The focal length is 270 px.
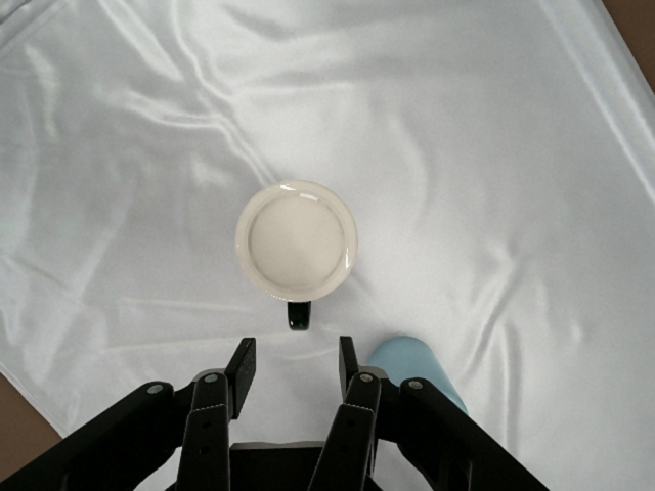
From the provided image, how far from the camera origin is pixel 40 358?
276mm

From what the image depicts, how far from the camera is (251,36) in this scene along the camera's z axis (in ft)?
0.847

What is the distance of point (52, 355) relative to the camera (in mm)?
276

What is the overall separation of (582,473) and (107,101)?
2.123 ft

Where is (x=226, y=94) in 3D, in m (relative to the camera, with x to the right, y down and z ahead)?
(-0.098, -0.146, 0.262)

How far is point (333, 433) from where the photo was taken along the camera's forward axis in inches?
3.04

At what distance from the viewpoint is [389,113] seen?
271 millimetres

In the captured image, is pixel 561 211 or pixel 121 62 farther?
pixel 561 211

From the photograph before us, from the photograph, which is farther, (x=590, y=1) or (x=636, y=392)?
(x=636, y=392)

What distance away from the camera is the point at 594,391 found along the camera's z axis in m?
0.306

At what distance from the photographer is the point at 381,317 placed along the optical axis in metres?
0.289

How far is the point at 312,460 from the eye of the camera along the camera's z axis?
7.6cm

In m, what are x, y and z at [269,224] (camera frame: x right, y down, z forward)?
(-0.041, -0.015, 0.190)

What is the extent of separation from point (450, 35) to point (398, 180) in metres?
0.149

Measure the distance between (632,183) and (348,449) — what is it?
1.311ft

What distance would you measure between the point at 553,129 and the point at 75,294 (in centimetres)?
51.4

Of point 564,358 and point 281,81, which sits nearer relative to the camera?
point 281,81
